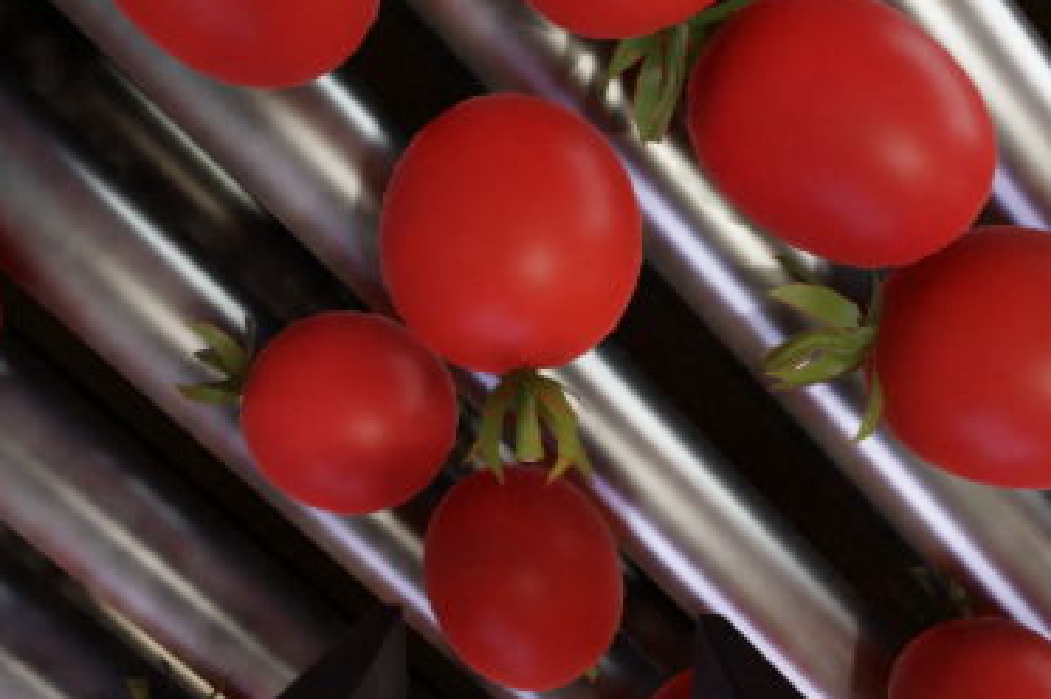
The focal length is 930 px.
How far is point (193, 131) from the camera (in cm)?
11.1
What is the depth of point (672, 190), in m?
0.108
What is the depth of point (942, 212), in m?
0.088
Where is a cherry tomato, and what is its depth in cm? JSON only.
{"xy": [542, 570], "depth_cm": 10.5}
